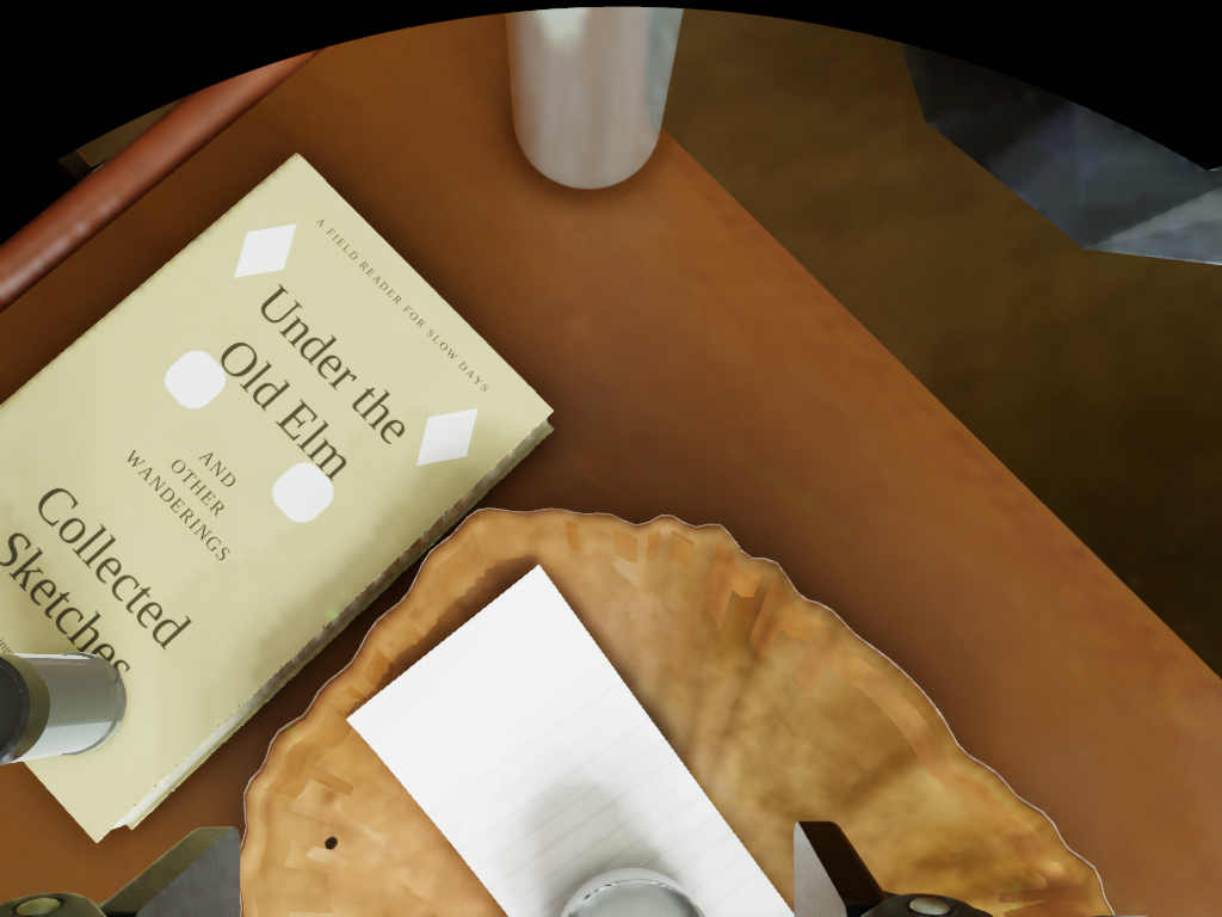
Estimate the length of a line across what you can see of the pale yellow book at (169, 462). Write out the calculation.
Actual size ≈ 13.7 cm
Edge pixels: (63, 351), (335, 637)
Size in pixels = √((335 - 63)² + (637 - 351)²) = 395 px
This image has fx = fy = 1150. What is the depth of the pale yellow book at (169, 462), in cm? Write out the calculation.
Distance = focal length · actual size / size in pixels = 1150 · 13.7 / 395 = 39.9 cm
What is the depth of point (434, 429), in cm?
40.1
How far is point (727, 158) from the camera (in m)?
0.945
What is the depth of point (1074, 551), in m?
0.438
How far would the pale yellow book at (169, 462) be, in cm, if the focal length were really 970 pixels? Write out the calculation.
Distance = focal length · actual size / size in pixels = 970 · 13.7 / 395 = 33.6 cm
